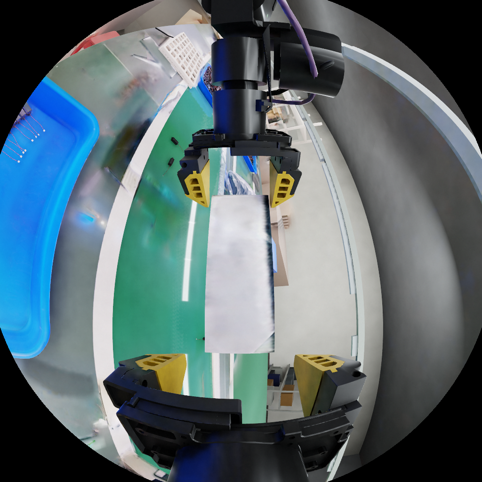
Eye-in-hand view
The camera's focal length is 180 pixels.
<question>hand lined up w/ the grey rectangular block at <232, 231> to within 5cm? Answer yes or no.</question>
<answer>no</answer>
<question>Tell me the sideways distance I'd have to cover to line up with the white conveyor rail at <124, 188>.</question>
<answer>left 22.7cm</answer>
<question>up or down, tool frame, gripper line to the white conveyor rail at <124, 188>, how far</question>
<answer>up 22.2cm</answer>
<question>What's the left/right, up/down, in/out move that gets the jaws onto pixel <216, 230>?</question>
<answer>left 2.9cm, then up 12.8cm, then forward 8.1cm</answer>
